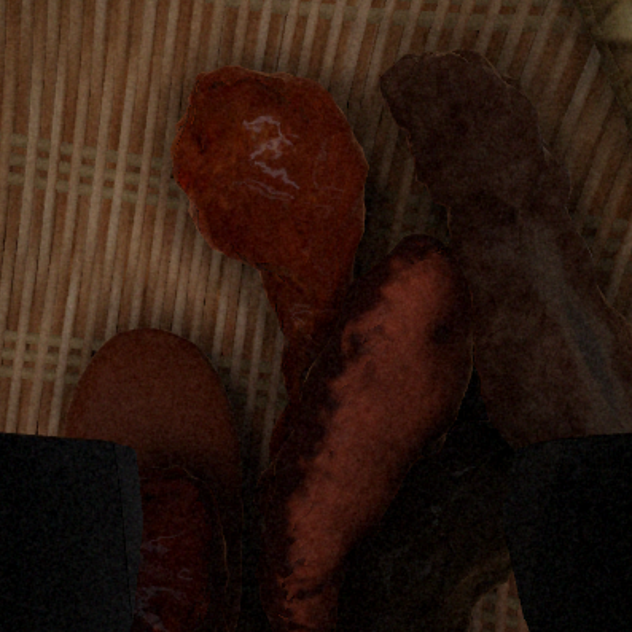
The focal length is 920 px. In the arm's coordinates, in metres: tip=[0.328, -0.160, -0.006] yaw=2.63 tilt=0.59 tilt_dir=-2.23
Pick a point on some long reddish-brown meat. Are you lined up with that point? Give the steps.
Long reddish-brown meat: at (543, 351)
Going straight down, the gripper lands at: (257, 372)
Gap right in the picture ~ 0.039 m
Gap up in the picture ~ 0.007 m
Picture right, in the arm's axes = (cos(yaw), sin(yaw)) = (cos(2.63), sin(2.63)) = (-0.872, 0.490)
Picture up, in the arm's axes = (-sin(yaw), cos(yaw)) = (-0.490, -0.872)
Move = gap right * picture right + gap up * picture up = 0.039 * (-0.872, 0.490) + 0.007 * (-0.490, -0.872) = (-0.037, 0.013) m
Target = tip + move = (0.328, -0.160) + (-0.037, 0.013) = (0.291, -0.147) m
Distance to move = sqrt((-0.037)**2 + 0.013**2) = 0.039 m
Lined up (within 0.02 m)? 0.039 >= 0.02, so no
